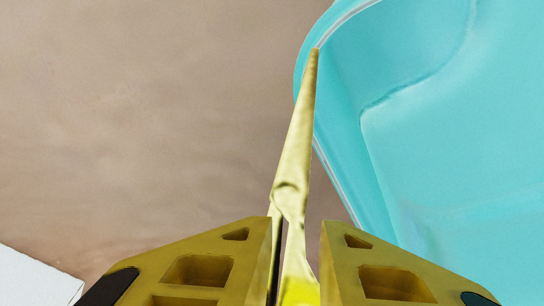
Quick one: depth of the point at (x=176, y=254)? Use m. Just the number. 0.070
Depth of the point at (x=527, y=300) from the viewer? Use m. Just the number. 0.138
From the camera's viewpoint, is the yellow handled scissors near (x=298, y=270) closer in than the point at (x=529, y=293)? yes
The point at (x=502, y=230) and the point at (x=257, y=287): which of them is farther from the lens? point at (x=502, y=230)
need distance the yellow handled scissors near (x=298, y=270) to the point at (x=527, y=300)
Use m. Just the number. 0.098
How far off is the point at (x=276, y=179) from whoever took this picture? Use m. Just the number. 0.086
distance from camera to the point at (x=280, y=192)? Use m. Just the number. 0.086
